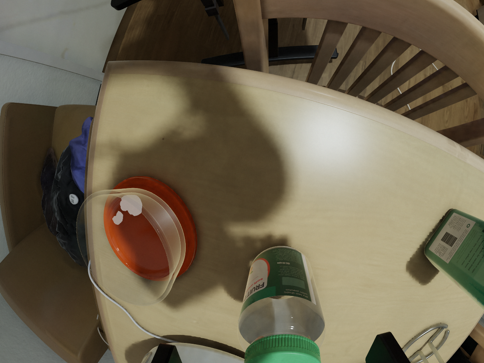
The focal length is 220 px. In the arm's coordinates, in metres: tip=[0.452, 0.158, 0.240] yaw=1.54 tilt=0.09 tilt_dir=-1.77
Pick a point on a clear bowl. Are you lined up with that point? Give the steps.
Clear bowl: pixel (130, 241)
Going straight down, the gripper lands at: (277, 220)
Offset right in the image ≈ -0.205 m
Offset up in the image ≈ -0.040 m
Image right, in the arm's axes = (cos(yaw), sin(yaw)) = (cos(1.54), sin(1.54)) = (0.031, 1.000)
Image up, in the arm's axes = (-sin(yaw), cos(yaw)) = (-1.000, 0.031)
Move = offset right * image right + offset up * image up = -0.205 * (0.031, 1.000) + (-0.040) * (-1.000, 0.031) = (0.034, -0.206) m
Goal = tip + move = (0.452, 0.158) + (0.034, -0.206) = (0.486, -0.048) m
Length of the move = sqrt(0.034^2 + (-0.206)^2) = 0.209 m
Lined up (within 0.02 m)? 0.209 >= 0.02, so no
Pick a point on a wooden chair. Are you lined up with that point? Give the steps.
Wooden chair: pixel (455, 40)
Going straight down, the gripper lands at: (277, 220)
Offset right in the image ≈ 0.207 m
Offset up in the image ≈ 0.227 m
Image right, in the arm's axes = (cos(yaw), sin(yaw)) = (cos(1.54), sin(1.54)) = (0.031, 1.000)
Image up, in the arm's axes = (-sin(yaw), cos(yaw)) = (-1.000, 0.031)
Move = offset right * image right + offset up * image up = 0.207 * (0.031, 1.000) + 0.227 * (-1.000, 0.031) = (-0.221, 0.214) m
Goal = tip + move = (0.452, 0.158) + (-0.221, 0.214) = (0.231, 0.372) m
Length of the move = sqrt((-0.221)^2 + 0.214^2) = 0.308 m
Lined up (within 0.02 m)? 0.308 >= 0.02, so no
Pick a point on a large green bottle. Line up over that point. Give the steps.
Large green bottle: pixel (476, 256)
Going straight down, the gripper lands at: (277, 220)
Offset right in the image ≈ 0.238 m
Offset up in the image ≈ -0.019 m
Image right, in the arm's axes = (cos(yaw), sin(yaw)) = (cos(1.54), sin(1.54)) = (0.031, 1.000)
Image up, in the arm's axes = (-sin(yaw), cos(yaw)) = (-1.000, 0.031)
Move = offset right * image right + offset up * image up = 0.238 * (0.031, 1.000) + (-0.019) * (-1.000, 0.031) = (0.026, 0.237) m
Goal = tip + move = (0.452, 0.158) + (0.026, 0.237) = (0.478, 0.395) m
Length of the move = sqrt(0.026^2 + 0.237^2) = 0.238 m
Lined up before the move (within 0.02 m)? 0.238 >= 0.02, so no
